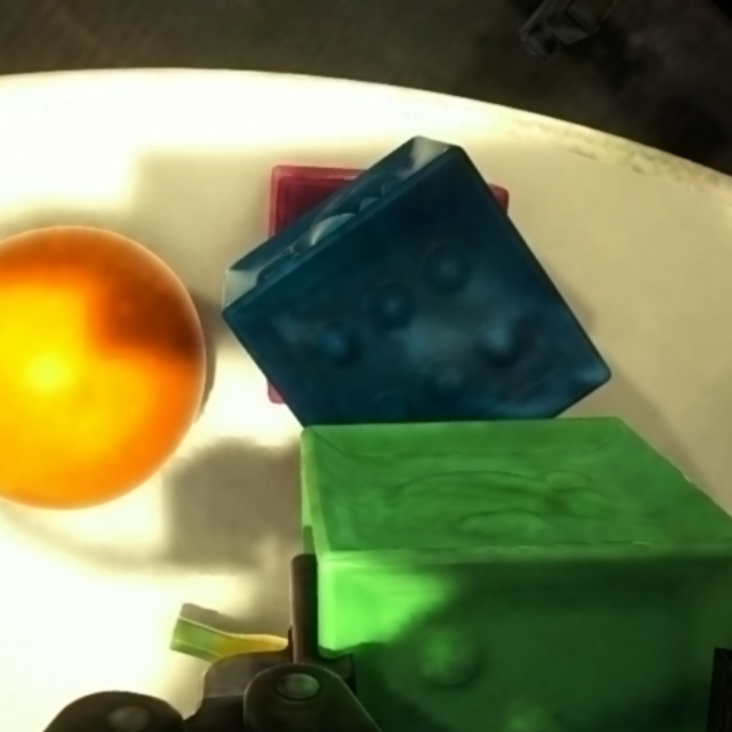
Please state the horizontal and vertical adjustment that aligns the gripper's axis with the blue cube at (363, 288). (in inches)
To line the gripper up with the blue cube at (363, 288), it should move 0.6 inches left and 1.6 inches up.
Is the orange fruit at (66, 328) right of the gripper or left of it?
To bring the tool in line with the orange fruit at (66, 328), nudge it left.
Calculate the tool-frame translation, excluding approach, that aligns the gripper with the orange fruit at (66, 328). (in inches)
In the gripper frame, pointing the fingers straight at the orange fruit at (66, 328) calls for a shift of 3.0 inches left and 1.1 inches up.
